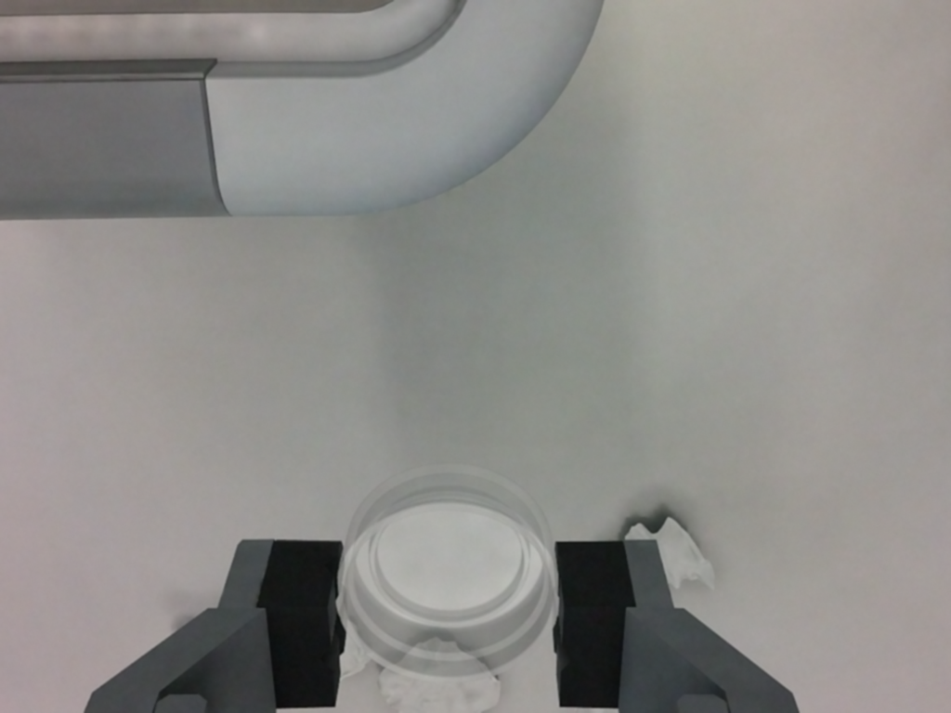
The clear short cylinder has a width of 3.1 cm.
